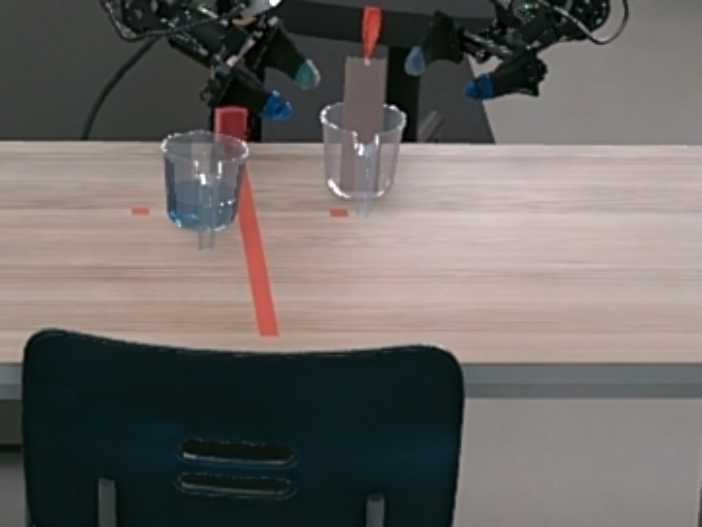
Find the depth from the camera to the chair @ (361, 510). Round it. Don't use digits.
Four hundred eleven centimetres
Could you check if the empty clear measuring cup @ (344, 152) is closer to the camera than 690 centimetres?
Yes
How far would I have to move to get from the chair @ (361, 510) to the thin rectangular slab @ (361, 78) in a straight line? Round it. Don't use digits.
Sixty-one centimetres
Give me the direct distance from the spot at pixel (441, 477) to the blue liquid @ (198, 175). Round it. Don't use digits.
Forty-four centimetres
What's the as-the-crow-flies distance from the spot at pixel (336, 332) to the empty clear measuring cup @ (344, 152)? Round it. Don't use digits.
Thirty-five centimetres
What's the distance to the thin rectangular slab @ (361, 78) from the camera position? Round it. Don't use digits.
Four hundred fifty-two centimetres
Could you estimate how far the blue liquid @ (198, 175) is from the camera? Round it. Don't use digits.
Four hundred thirty-one centimetres
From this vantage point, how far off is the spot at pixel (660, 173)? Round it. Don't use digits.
Four hundred sixty-one centimetres
